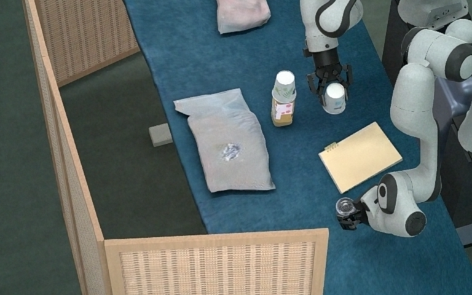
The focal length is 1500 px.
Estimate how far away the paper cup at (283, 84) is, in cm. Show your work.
Physical span ≈ 10.1 cm
Endpoints: (283, 70), (283, 103)
Span in the image = 103 − 70 = 33 px
Depth = focal length × physical span ÷ span in the image = 1500 × 10.1 ÷ 33 = 459.1 cm
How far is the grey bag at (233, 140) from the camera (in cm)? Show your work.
Physical span ≈ 20.3 cm
Endpoints: (199, 155), (261, 129)
Span in the image = √((261 − 199)² + (155 − 129)²) = 67 px
Depth = focal length × physical span ÷ span in the image = 1500 × 20.3 ÷ 67 = 454.5 cm
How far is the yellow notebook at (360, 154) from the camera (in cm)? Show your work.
Physical span ≈ 21.8 cm
Endpoints: (328, 173), (388, 140)
Span in the image = √((388 − 328)² + (173 − 140)²) = 68 px
Depth = focal length × physical span ÷ span in the image = 1500 × 21.8 ÷ 68 = 480.9 cm
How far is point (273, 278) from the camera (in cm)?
348.8
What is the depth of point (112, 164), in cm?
536.5
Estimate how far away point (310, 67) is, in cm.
468.2
